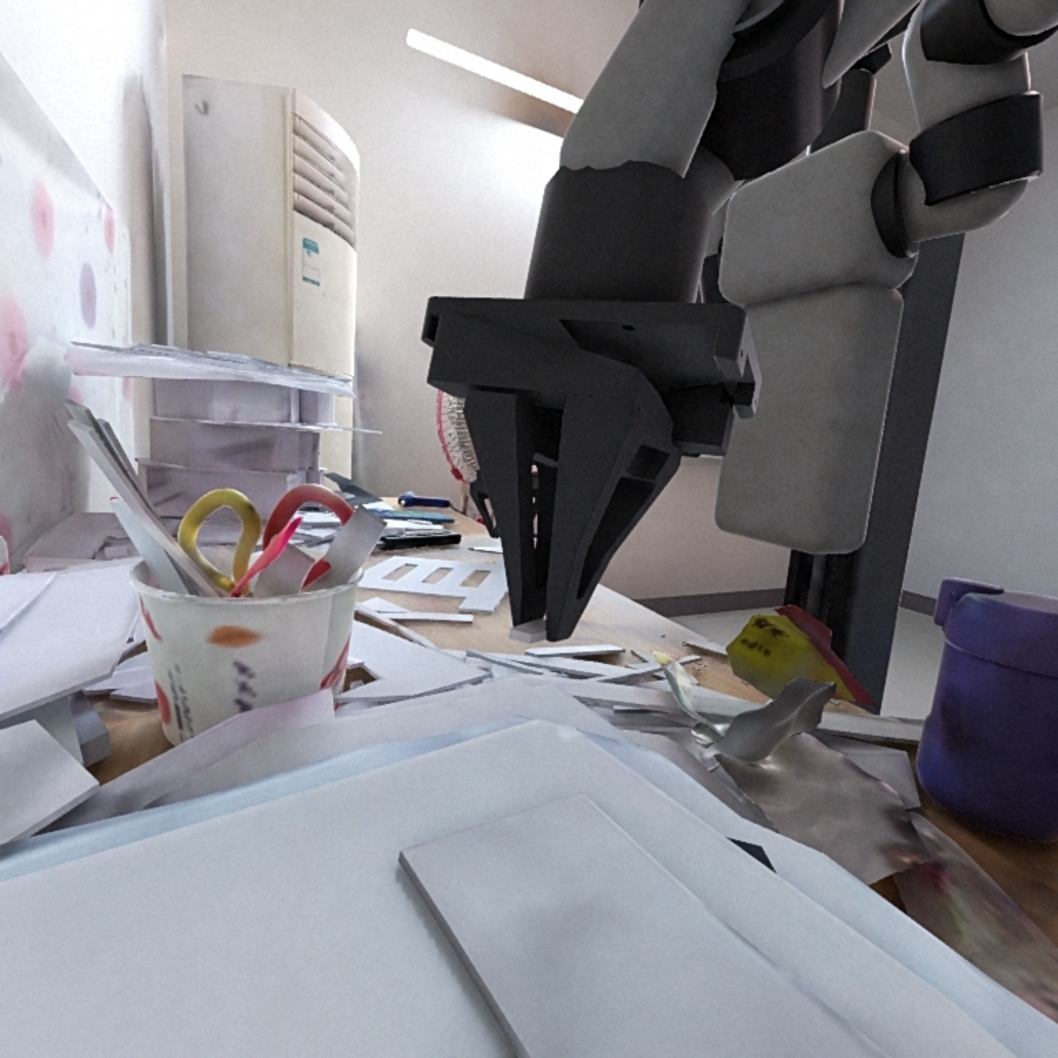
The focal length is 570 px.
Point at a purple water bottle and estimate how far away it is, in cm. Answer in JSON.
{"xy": [1017, 784], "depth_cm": 28.3}
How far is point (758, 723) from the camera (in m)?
0.269
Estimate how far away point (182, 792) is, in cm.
20.2
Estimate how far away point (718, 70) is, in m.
0.161
